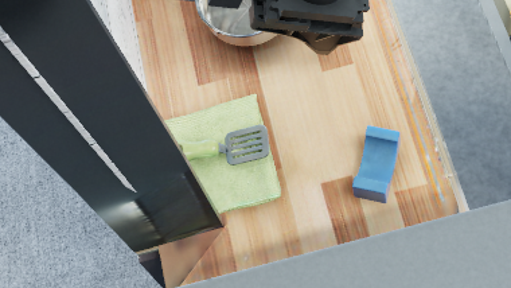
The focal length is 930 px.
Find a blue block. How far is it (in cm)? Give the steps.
Pixel: (365, 186)
Endpoints: (368, 200), (384, 129)
Span in the image = √((384 − 368)² + (200 − 129)²) = 73 px
True span ≈ 6.5 cm
Distance = focal length × true span ÷ span in the image = 930 × 6.5 ÷ 73 = 82.8 cm
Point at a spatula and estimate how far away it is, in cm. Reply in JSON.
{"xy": [202, 147], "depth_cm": 85.3}
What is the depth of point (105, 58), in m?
0.559
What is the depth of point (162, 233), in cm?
82.2
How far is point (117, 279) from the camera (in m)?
1.425
